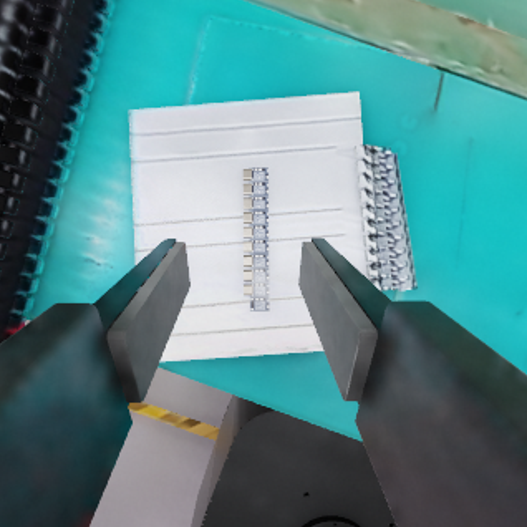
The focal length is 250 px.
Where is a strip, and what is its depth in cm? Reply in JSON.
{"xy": [396, 274], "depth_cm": 19.5}
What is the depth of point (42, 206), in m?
0.194
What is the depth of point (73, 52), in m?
0.189
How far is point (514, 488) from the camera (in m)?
0.021
